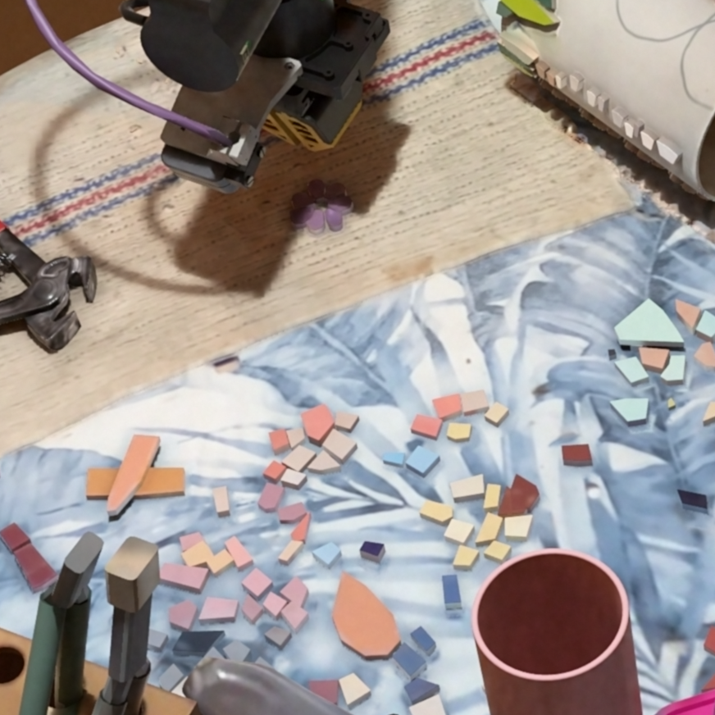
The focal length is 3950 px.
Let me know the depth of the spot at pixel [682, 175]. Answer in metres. 2.18 m.
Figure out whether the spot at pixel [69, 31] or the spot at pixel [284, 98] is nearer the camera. The spot at pixel [284, 98].
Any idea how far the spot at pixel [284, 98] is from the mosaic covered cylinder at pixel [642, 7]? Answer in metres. 0.20 m.
